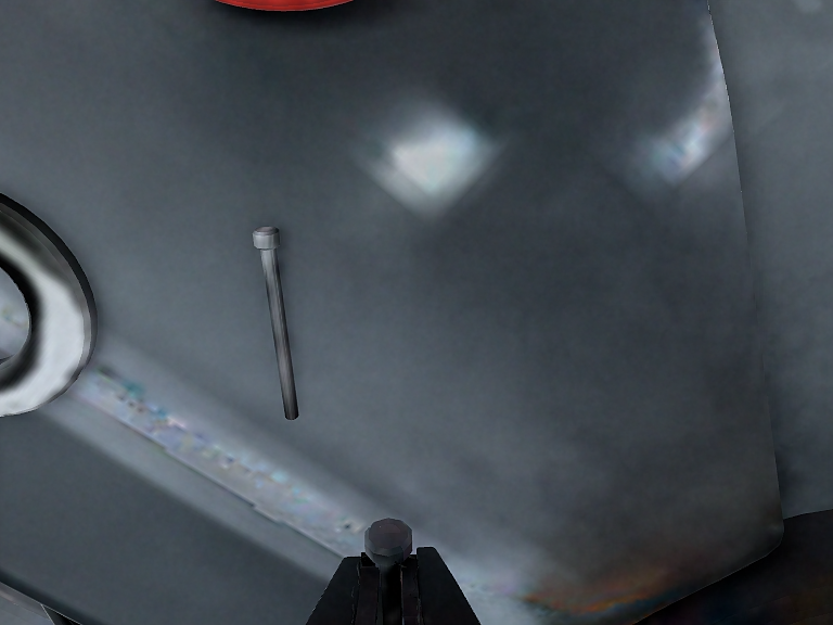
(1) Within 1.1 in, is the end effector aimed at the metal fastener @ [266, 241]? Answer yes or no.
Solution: No.
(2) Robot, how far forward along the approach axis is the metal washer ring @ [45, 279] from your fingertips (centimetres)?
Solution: 2.9 cm.
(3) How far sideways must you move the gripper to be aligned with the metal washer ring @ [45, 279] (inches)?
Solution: Left 2.2 in.
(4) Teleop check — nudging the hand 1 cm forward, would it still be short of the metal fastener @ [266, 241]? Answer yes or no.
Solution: Yes.
